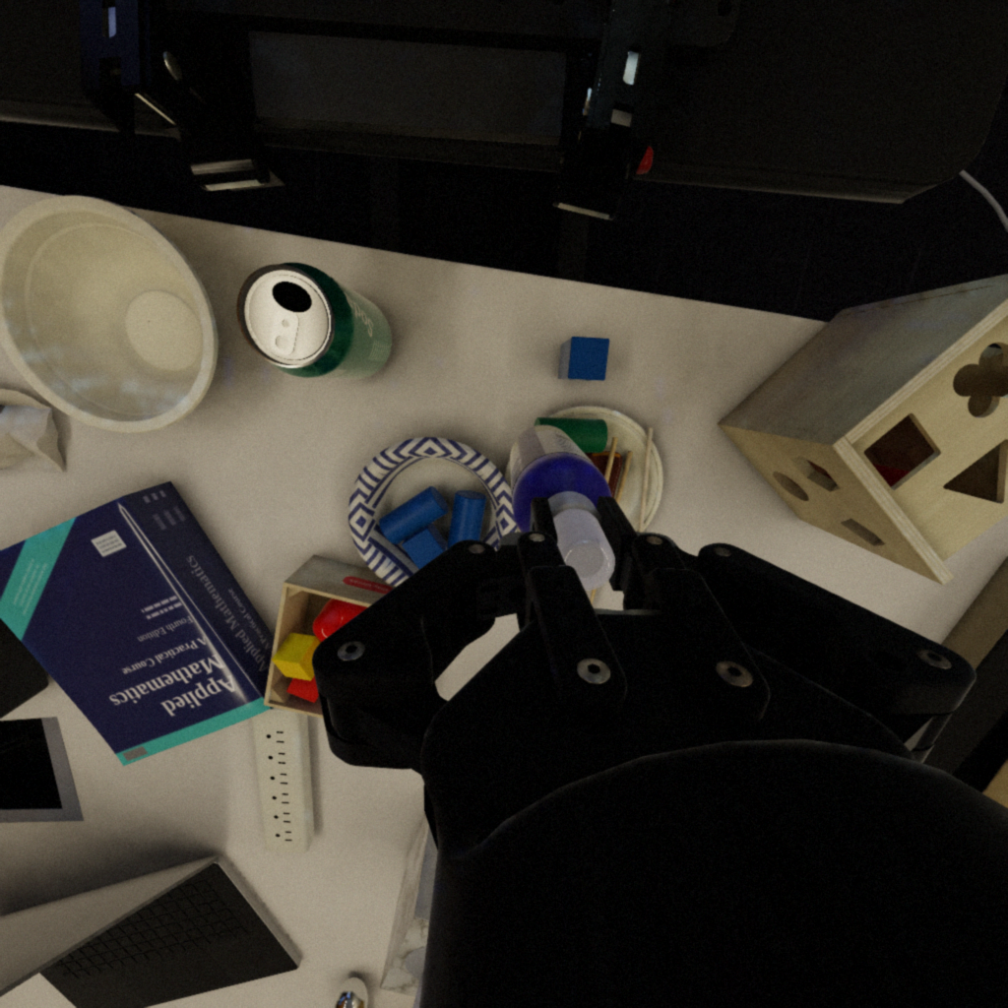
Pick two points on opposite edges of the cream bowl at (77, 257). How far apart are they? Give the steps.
Actual span ≈ 15.7 cm
Edges: (109, 200), (109, 430)
Span in the image = 430 - 200 = 230 px
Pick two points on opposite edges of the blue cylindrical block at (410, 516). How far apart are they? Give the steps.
Actual span ≈ 6.3 cm
Edges: (383, 534), (442, 496)
Span in the image = sqrt((442 - 383)^2 + (534 - 496)^2) = 70 px
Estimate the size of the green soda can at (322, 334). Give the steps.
Actual span ≈ 11.2 cm
Edges: (243, 284), (379, 370)
Span in the image = sqrt((379 - 243)^2 + (370 - 284)^2) = 161 px
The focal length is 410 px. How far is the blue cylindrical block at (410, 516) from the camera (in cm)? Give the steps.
Depth = focal length * actual span / span in the image = 410 * 6.3 / 70 = 36.9 cm
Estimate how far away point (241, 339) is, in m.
0.356
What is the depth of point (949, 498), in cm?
26.9
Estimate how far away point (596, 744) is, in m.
0.067
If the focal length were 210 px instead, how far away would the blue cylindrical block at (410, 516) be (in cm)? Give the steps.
Depth = focal length * actual span / span in the image = 210 * 6.3 / 70 = 18.9 cm
